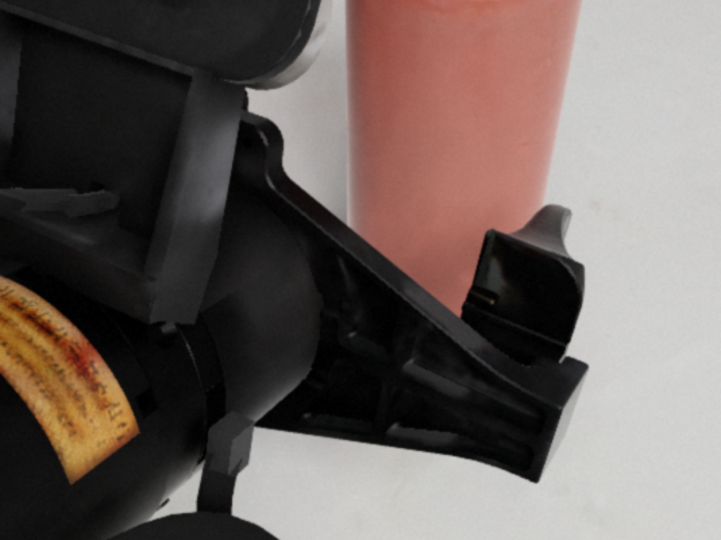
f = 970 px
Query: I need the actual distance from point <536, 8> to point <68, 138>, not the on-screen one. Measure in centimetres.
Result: ~14.0 centimetres
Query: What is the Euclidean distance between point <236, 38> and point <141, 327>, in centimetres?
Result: ~5.1 centimetres
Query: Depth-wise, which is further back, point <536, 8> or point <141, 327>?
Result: point <536, 8>
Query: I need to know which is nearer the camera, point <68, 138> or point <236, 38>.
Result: point <236, 38>
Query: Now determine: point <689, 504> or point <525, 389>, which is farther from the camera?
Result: point <689, 504>
